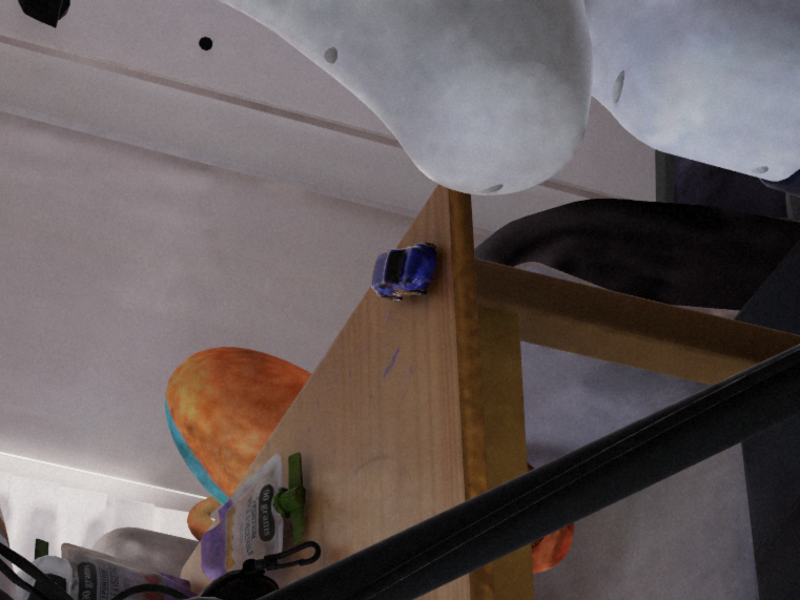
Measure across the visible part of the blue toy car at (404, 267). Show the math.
Real size ≈ 3.2 cm
Edge pixels: (404, 247), (404, 296)
Size in the image = 296 - 247 = 49 px
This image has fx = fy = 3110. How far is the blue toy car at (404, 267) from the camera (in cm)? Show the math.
Distance from the camera = focal length · real size / size in the image = 3110 · 3.2 / 49 = 203.1 cm
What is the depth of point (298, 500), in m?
2.132
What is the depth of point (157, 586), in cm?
177.8
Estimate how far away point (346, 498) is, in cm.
206.2
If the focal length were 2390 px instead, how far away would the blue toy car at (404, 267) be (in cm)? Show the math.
Distance from the camera = focal length · real size / size in the image = 2390 · 3.2 / 49 = 156.1 cm
